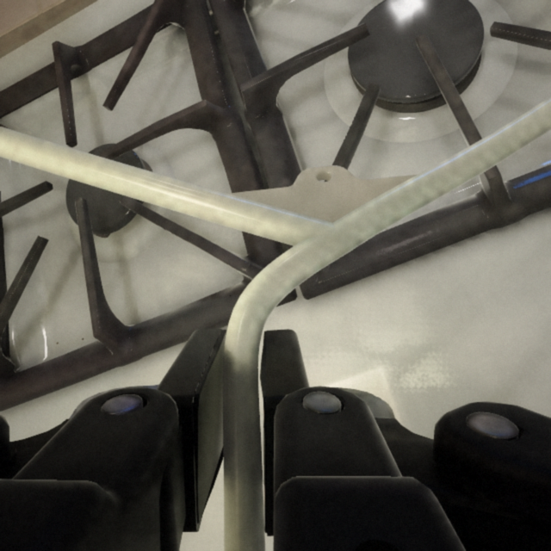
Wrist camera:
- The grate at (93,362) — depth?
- 28.7 cm
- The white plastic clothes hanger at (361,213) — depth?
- 10.1 cm
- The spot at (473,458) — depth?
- 4.7 cm
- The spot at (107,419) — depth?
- 5.3 cm
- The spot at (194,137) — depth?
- 34.0 cm
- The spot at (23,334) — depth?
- 32.9 cm
